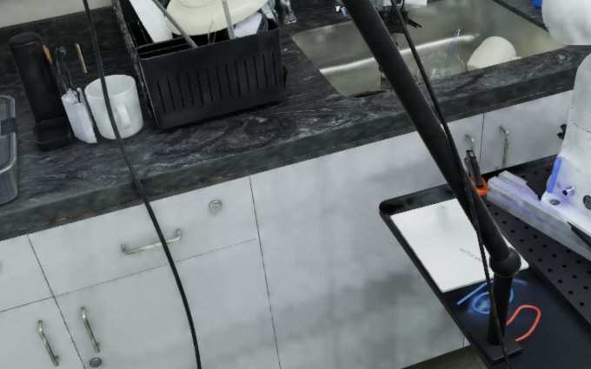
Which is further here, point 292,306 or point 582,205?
point 292,306

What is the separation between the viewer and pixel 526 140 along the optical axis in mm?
1376

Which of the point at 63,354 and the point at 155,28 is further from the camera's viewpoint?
the point at 63,354

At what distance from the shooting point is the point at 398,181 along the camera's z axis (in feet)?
4.341

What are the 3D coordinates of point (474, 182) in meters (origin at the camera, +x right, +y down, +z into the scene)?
(0.324, -0.003, 1.186)

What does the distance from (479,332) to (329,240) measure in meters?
0.473

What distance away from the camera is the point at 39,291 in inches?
46.72

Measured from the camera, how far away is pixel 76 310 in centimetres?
123.7

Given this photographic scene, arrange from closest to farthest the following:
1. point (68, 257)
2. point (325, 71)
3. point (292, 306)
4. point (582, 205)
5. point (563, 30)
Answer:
point (563, 30), point (582, 205), point (68, 257), point (292, 306), point (325, 71)

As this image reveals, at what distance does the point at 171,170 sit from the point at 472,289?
0.535 meters

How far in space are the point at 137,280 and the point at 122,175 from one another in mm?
226

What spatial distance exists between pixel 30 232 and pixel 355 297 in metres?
0.703

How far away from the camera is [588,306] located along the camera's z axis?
3.100 ft

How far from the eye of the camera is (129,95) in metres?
1.195

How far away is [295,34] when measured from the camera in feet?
5.216

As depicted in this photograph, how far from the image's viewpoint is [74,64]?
153.3cm

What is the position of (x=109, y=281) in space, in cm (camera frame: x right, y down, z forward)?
(-34.9, 18.2, 122.5)
